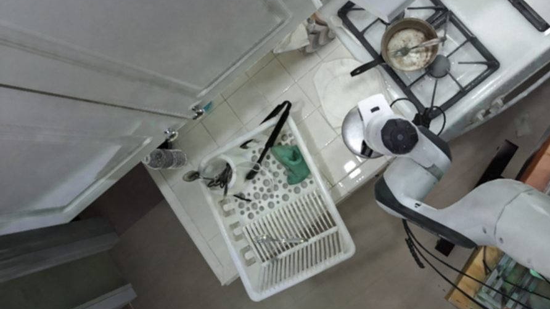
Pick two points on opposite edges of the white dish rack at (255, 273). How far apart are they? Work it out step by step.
Real size ~ 34.3 cm
Edge pixels: (221, 234), (324, 184)
Size in the image = sqrt((324 - 221)**2 + (234 - 184)**2) = 114 px
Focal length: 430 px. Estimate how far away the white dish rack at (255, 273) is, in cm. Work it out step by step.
Distance from the camera = focal length * real size / size in the image = 430 * 34.3 / 114 = 129.4 cm
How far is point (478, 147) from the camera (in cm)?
210.0
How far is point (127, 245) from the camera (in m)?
2.46
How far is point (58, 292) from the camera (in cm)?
204.0
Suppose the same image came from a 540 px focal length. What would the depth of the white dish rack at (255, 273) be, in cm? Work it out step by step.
Distance from the camera = focal length * real size / size in the image = 540 * 34.3 / 114 = 162.5 cm
